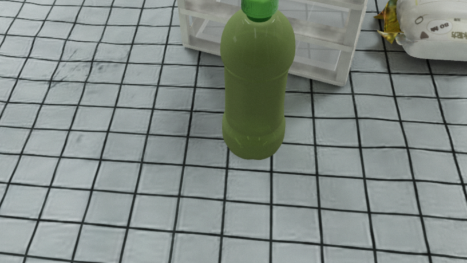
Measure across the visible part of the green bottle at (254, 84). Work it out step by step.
Real size ≈ 5.7 cm
Edges: (225, 84), (286, 84)
Size in pixels = 286 - 225 = 61 px
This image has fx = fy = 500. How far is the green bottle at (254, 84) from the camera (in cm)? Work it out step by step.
Depth = focal length * real size / size in pixels = 500 * 5.7 / 61 = 46.7 cm
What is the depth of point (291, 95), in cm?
60.4
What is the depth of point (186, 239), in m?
0.49
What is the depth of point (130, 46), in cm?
69.0
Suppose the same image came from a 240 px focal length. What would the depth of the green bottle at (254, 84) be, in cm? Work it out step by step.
Depth = focal length * real size / size in pixels = 240 * 5.7 / 61 = 22.4 cm
